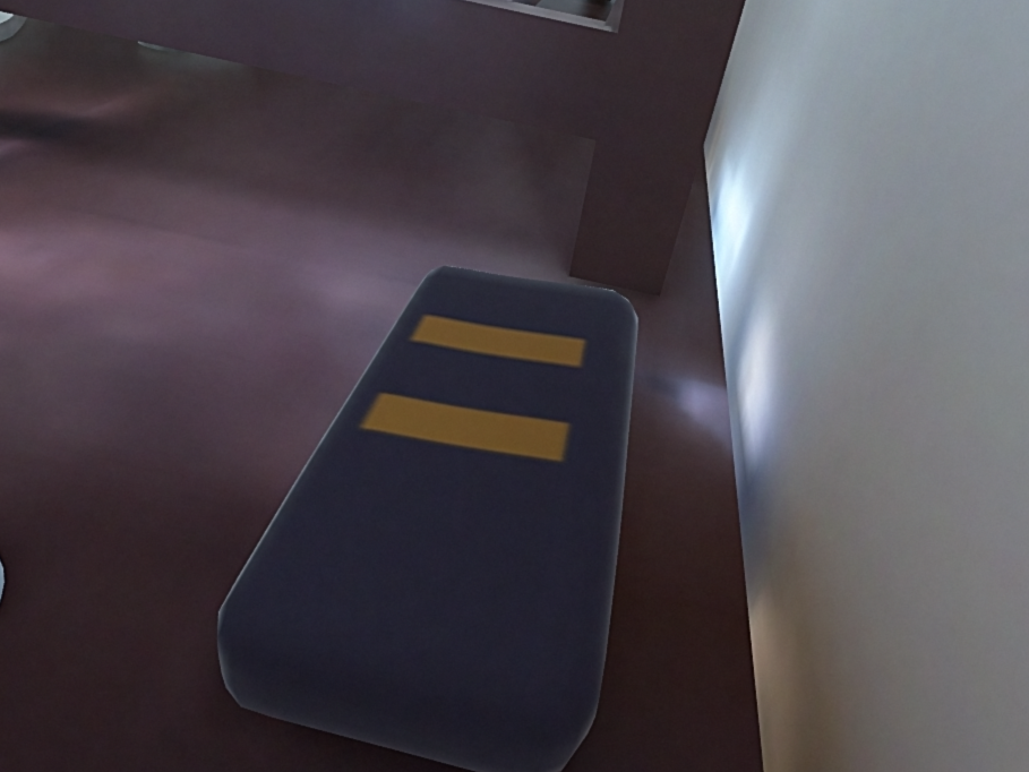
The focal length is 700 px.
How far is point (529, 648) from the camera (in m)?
0.15
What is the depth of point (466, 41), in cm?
30.3
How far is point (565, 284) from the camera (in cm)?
27.4
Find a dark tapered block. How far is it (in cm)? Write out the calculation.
Pixel: (456, 532)
Edges: (288, 491), (619, 543)
Size in pixels = √((619 - 288)² + (543 - 491)²) = 335 px
True size ≈ 8.5 cm
Depth = focal length · true size / size in pixels = 700 · 8.5 / 335 = 17.8 cm
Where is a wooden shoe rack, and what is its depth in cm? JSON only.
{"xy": [487, 8], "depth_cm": 29.5}
